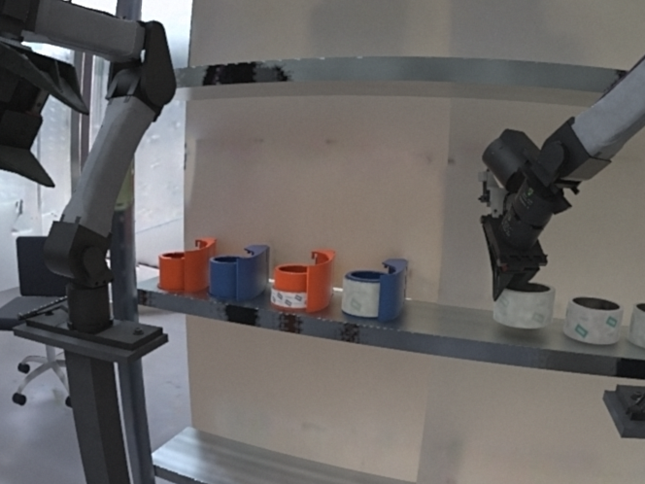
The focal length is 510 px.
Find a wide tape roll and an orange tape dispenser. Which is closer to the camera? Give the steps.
Wide tape roll: at (579, 317), depth ≈ 70.7 cm
Orange tape dispenser: at (301, 278), depth ≈ 82.1 cm
Depths: 70.7 < 82.1
Answer: wide tape roll
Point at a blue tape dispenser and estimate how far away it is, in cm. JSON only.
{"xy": [390, 302], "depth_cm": 79.0}
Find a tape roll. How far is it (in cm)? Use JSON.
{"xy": [538, 298], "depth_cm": 71.7}
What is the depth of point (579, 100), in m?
0.694
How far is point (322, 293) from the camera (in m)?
0.835
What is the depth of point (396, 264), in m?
0.852
